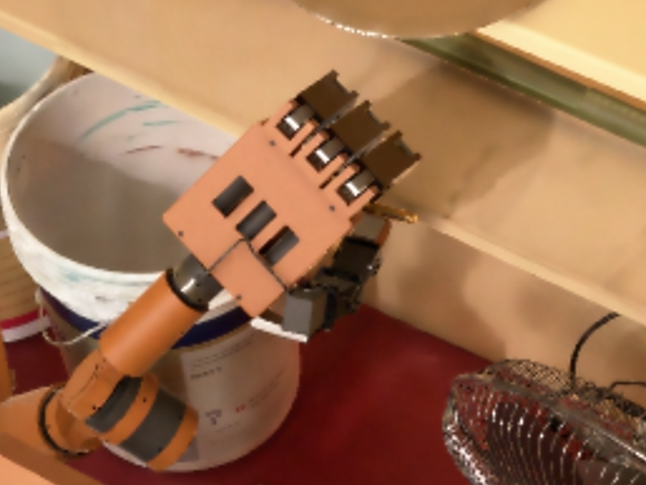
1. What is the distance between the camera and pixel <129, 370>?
Its depth is about 1.7 metres.
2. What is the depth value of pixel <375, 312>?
Around 2.4 metres.
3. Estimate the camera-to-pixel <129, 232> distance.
It's 2.3 metres away.
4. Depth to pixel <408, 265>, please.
The depth is 2.3 metres.
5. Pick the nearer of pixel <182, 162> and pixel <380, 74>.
Pixel <380, 74> is nearer.
